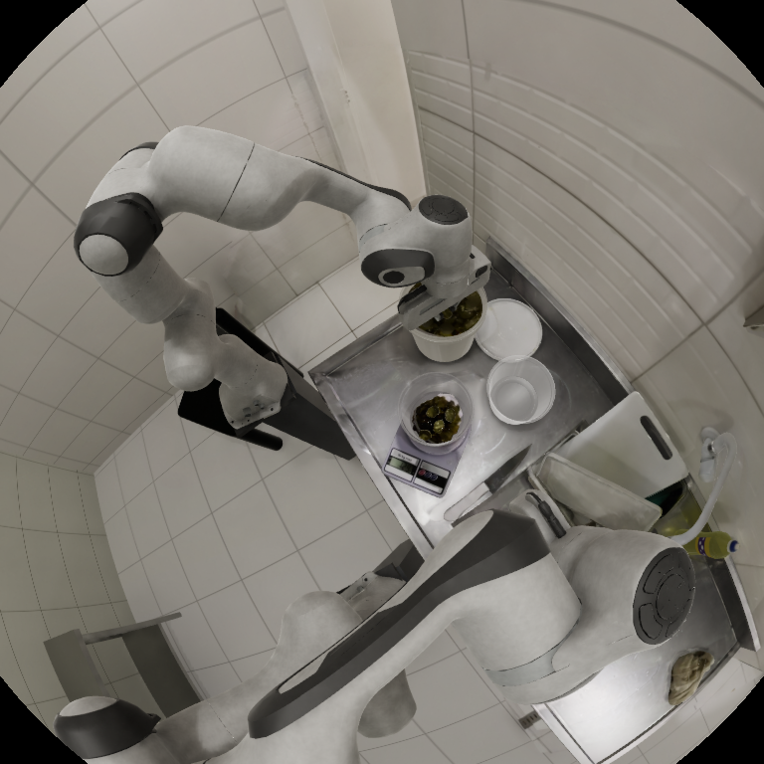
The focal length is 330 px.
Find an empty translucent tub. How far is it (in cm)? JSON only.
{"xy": [520, 392], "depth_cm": 76.9}
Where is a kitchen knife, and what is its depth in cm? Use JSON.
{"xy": [487, 486], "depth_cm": 70.0}
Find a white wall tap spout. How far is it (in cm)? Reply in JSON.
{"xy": [721, 439], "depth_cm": 36.8}
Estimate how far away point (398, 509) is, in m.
0.724
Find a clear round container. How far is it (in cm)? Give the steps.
Pixel: (422, 385)
Endpoints: (408, 435), (462, 382)
Size in pixels = √((462 − 408)² + (435 − 382)²) = 76 px
Actual size ≈ 15.5 cm
Depth = focal length × actual size ÷ size in pixels = 330 × 15.5 ÷ 76 = 67.3 cm
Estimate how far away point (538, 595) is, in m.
0.173
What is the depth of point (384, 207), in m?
0.471
